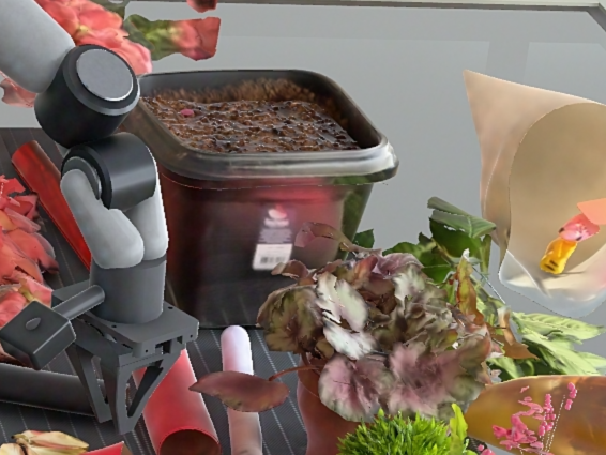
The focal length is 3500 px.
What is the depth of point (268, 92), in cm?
318.4
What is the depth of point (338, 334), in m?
2.749
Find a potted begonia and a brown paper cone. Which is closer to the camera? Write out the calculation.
Potted begonia: pixel (351, 360), depth ≈ 279.8 cm
Brown paper cone: pixel (600, 217), depth ≈ 321.0 cm
Depths: 279.8 < 321.0
Answer: potted begonia
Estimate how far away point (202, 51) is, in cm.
365.7
